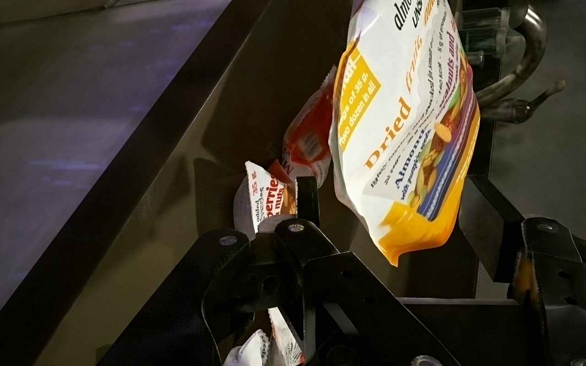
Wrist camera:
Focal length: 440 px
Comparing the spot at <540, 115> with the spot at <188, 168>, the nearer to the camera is the spot at <188, 168>.
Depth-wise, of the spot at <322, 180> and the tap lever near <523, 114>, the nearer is the spot at <322, 180>.
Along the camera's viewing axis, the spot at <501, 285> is 759 millimetres out.
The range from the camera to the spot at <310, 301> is 99 millimetres.
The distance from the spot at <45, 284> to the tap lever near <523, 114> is 891 millimetres.
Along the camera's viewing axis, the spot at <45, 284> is 194 millimetres out.
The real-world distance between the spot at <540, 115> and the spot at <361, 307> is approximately 1048 millimetres.
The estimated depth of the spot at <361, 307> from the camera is 83 millimetres.
